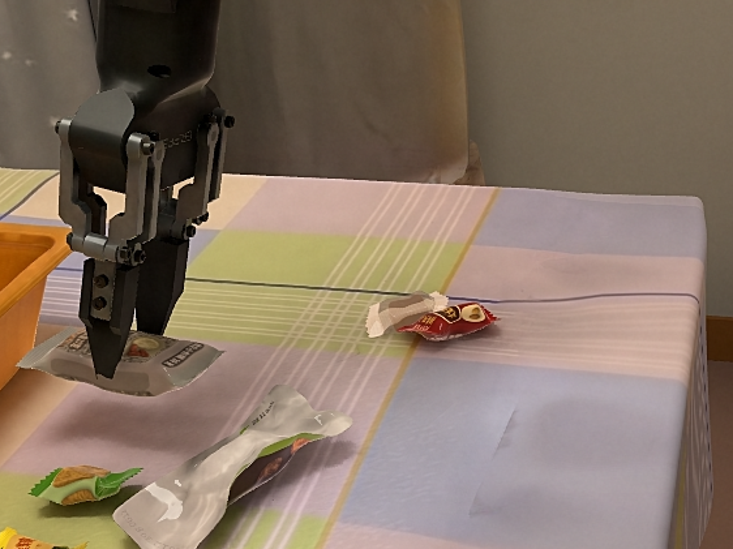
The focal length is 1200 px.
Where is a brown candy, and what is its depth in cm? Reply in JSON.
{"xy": [381, 317], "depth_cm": 63.5}
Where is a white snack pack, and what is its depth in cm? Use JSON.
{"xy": [197, 483], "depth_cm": 50.0}
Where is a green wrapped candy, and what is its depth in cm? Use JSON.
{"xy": [88, 483], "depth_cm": 51.2}
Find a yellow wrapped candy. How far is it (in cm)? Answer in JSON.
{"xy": [8, 548], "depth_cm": 48.5}
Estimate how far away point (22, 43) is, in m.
1.509
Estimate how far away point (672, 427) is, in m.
0.530
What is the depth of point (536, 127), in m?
1.954
